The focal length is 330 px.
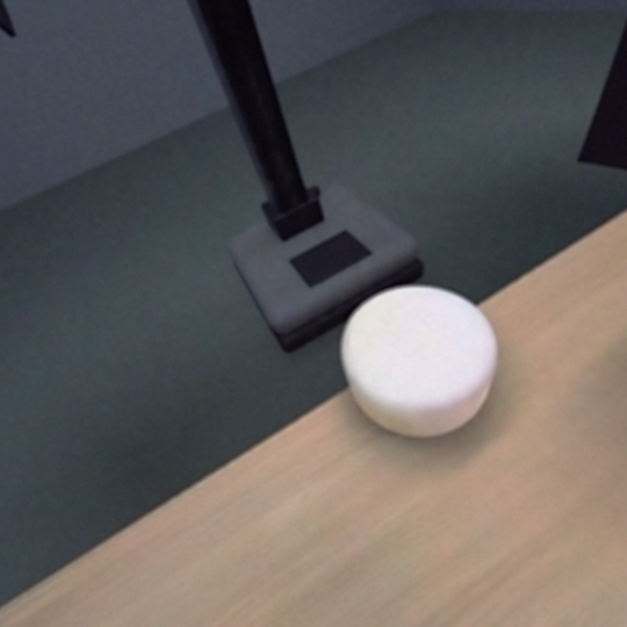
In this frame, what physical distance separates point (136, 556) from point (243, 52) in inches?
34.66

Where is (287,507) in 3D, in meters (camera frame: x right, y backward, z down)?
(-0.011, -0.142, 0.085)

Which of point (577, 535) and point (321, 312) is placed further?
point (321, 312)

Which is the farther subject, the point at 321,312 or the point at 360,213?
the point at 360,213

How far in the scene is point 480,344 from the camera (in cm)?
12.7

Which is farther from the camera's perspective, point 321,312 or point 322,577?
point 321,312

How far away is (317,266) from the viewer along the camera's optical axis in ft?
3.041

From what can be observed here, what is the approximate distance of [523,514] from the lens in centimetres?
11.8

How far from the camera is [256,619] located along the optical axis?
0.120 m

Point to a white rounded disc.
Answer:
(413,354)

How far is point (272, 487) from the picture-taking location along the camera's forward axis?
150mm

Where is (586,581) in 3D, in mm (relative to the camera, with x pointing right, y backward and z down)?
(90, -102, 88)

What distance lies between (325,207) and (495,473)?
3.535 feet

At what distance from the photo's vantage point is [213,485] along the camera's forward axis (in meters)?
0.158

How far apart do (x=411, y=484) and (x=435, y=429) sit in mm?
26

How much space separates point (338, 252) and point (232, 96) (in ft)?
1.433

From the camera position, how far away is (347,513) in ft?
0.440

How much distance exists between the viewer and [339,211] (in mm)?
1084
